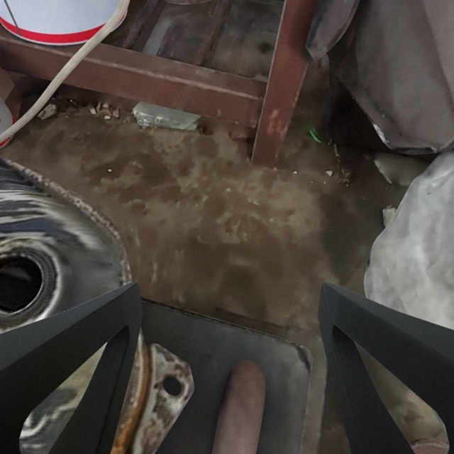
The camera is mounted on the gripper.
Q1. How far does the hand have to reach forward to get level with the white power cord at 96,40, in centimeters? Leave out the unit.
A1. 27.2

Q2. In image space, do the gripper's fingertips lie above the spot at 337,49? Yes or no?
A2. No

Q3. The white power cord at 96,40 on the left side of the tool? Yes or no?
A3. Yes

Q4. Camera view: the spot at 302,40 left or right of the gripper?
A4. right

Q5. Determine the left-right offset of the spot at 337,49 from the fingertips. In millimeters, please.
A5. right: 133

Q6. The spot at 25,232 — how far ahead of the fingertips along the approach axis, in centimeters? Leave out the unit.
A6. 11.9

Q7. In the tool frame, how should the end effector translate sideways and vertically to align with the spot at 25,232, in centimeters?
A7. left: 14.2, down: 2.9

